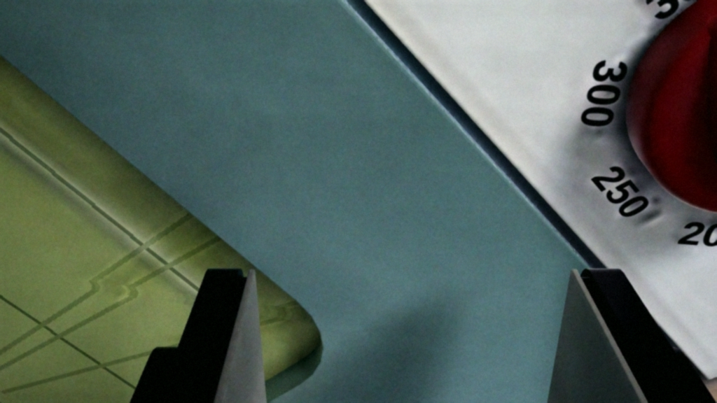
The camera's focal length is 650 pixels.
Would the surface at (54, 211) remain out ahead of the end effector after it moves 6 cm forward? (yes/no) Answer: no
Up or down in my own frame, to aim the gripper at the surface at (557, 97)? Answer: up
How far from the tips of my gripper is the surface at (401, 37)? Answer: 5.0 cm
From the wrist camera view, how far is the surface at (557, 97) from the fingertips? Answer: 4.7 cm
